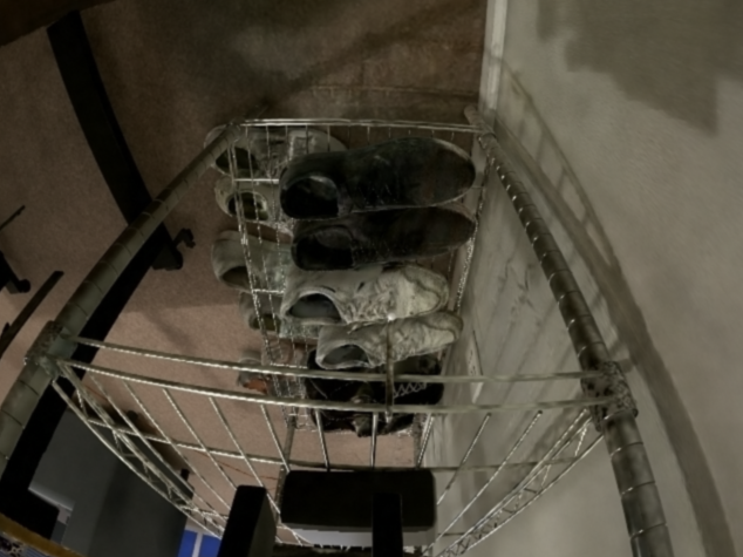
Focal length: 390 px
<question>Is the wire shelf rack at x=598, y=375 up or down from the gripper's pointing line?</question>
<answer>Down</answer>
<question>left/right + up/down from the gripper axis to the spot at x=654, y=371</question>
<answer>Right 19.7 cm and down 3.0 cm</answer>
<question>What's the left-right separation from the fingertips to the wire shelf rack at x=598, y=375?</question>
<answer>Right 15.0 cm</answer>
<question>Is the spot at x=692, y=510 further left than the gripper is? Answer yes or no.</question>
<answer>No</answer>
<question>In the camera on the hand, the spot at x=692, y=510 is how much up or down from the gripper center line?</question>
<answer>Down 7.8 cm</answer>
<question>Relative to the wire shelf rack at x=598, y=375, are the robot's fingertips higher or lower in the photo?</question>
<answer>Lower</answer>
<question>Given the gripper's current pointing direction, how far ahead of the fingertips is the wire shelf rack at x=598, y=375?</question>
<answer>~10.3 cm</answer>
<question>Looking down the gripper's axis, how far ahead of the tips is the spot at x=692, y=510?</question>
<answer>~1.8 cm</answer>
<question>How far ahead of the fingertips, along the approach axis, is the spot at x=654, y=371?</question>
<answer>~10.1 cm</answer>
